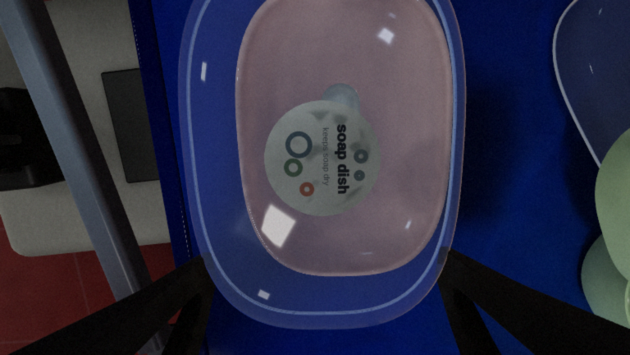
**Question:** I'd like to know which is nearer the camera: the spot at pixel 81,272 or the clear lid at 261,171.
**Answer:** The clear lid at 261,171

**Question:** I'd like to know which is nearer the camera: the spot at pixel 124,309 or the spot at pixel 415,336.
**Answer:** The spot at pixel 124,309

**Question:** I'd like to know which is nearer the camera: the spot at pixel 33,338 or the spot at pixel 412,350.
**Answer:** The spot at pixel 412,350

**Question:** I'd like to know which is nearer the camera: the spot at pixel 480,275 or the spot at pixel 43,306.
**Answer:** The spot at pixel 480,275

